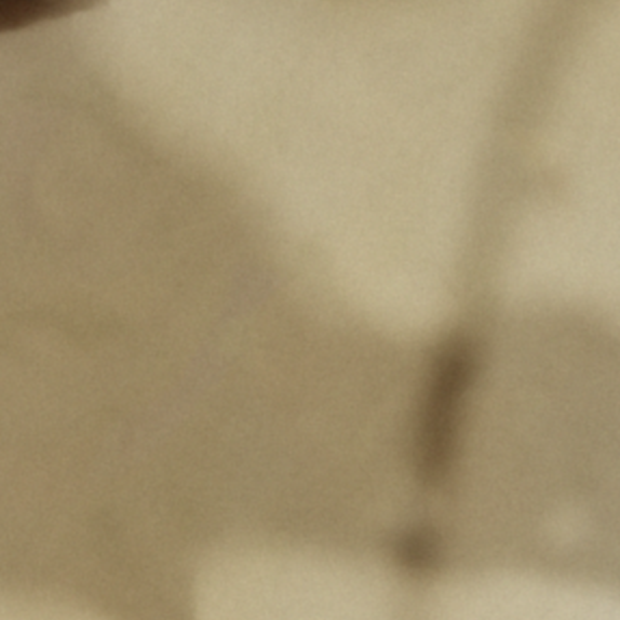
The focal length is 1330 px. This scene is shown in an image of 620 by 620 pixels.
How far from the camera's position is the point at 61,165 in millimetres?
219

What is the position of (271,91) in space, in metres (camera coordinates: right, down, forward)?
(-0.006, -0.034, 0.215)

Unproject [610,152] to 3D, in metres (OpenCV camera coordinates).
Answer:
(0.048, -0.025, 0.211)

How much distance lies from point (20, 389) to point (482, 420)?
75 millimetres

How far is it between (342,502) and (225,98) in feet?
0.221

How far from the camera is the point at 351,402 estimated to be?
0.710 feet

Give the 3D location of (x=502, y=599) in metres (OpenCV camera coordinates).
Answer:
(0.032, 0.048, 0.216)

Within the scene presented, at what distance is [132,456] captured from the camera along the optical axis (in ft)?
0.722

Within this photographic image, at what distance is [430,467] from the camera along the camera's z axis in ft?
0.708

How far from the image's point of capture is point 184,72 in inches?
8.52

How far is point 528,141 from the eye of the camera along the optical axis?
0.212 meters

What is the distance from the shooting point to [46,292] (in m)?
0.220

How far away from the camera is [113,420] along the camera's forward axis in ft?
0.722

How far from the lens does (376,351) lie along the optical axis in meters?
0.216
